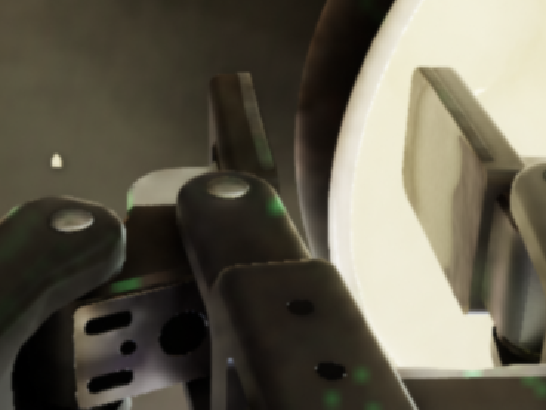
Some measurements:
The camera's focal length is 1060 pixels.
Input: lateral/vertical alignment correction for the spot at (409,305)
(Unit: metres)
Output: Right by 0.019 m and down by 0.040 m.
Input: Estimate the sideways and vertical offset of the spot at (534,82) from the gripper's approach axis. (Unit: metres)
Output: Right by 0.053 m and down by 0.014 m.
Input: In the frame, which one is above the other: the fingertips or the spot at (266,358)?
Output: The fingertips.
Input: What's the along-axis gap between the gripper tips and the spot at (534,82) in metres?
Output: About 0.051 m.
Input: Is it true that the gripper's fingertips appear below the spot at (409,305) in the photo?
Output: No.
